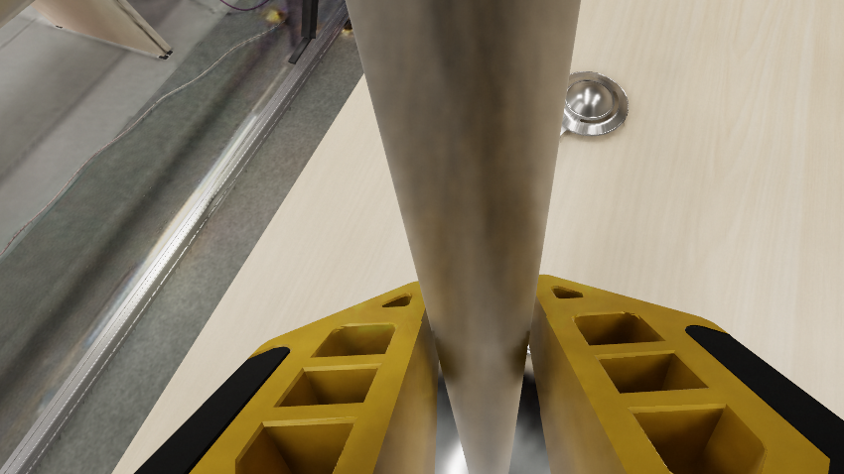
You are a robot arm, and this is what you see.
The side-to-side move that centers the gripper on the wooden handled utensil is 11 cm right.
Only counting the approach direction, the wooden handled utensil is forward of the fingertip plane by 28 cm.
